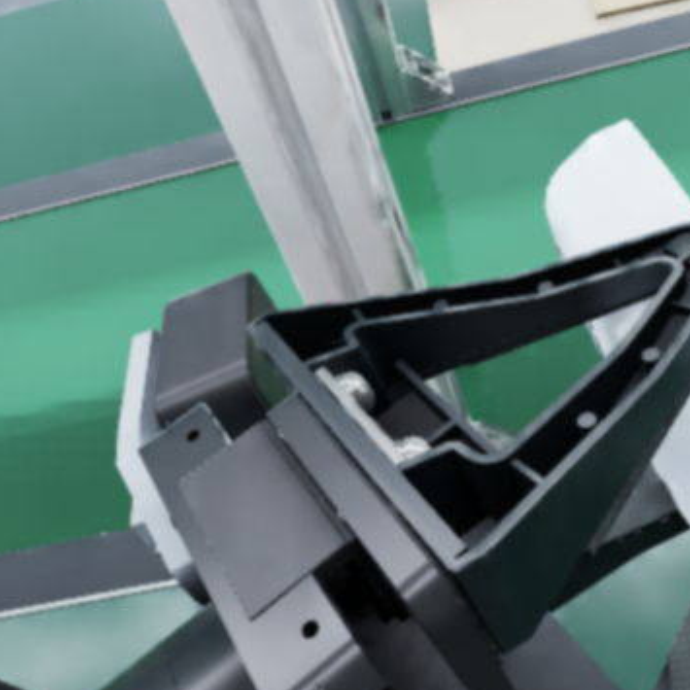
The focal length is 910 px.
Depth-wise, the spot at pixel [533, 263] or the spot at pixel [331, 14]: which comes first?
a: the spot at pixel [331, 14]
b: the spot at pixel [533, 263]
a
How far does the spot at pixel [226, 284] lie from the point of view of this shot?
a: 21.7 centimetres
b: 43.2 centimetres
a
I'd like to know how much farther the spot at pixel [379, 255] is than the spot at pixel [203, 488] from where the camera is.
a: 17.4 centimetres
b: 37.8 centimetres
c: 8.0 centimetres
a
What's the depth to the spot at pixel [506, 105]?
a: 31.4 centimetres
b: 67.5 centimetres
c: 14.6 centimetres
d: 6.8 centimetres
b
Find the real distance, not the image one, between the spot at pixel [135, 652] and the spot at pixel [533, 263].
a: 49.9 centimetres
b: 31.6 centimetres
b
